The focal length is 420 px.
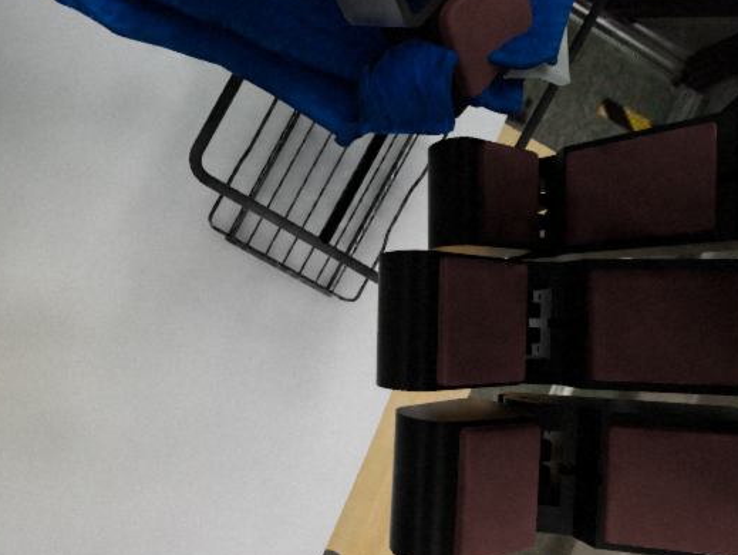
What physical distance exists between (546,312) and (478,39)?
0.06 meters

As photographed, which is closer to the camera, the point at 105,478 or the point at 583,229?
the point at 583,229

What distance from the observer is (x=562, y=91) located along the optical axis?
3.898 ft

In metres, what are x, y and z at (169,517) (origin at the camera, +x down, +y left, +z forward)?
(0.247, 0.205, 0.390)

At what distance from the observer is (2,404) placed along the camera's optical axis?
1.161ft

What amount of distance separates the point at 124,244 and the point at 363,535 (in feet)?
1.35

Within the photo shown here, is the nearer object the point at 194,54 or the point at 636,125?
the point at 194,54

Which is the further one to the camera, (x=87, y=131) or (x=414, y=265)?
(x=87, y=131)

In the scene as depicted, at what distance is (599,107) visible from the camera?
121.6cm

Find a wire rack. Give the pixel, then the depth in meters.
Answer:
[371, 151], 0.164 meters

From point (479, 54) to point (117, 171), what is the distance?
381mm

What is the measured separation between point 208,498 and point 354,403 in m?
0.18

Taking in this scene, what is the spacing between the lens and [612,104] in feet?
4.02

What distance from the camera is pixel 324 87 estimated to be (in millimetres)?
113

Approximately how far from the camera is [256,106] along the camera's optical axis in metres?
0.41

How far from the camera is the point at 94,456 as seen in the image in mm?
373

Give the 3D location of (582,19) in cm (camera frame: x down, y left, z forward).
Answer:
(-62.9, -52.4, 115.7)

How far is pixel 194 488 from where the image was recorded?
39.6 cm
